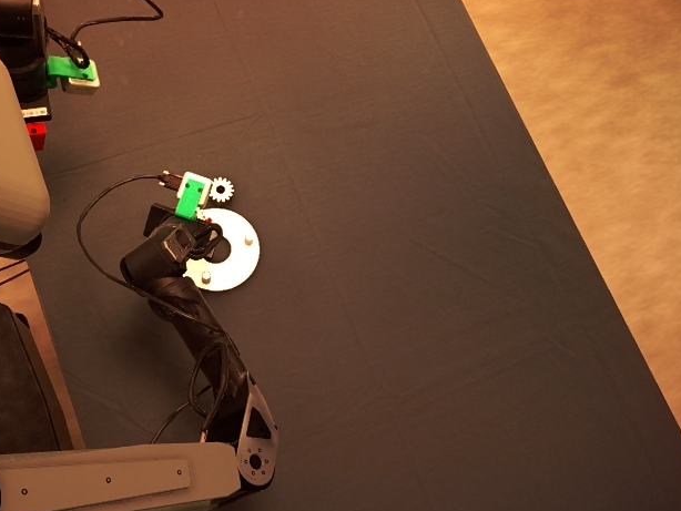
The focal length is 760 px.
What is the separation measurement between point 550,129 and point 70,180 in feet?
5.576

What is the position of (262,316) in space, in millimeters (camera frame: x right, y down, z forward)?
(-124, 97, 1207)

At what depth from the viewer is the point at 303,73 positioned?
135.3cm

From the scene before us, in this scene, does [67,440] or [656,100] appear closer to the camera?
[67,440]

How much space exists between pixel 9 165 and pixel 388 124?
863 mm

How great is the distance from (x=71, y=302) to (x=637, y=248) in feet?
5.969

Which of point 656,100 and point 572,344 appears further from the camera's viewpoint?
point 656,100

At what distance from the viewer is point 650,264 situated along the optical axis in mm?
2379

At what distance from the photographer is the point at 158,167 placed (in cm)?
125.3

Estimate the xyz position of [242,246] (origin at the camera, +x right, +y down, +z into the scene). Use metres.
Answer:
(-0.159, -0.014, 1.228)

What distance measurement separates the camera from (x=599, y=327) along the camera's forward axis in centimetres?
129.9

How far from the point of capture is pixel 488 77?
1417 mm

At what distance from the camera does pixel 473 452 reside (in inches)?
47.13

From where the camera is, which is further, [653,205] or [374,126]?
[653,205]

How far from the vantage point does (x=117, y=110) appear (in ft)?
4.173

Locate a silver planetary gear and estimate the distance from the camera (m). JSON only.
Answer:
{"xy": [226, 197], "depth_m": 1.230}

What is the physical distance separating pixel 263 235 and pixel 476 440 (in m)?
0.474

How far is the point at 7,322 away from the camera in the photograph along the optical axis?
1.699 meters
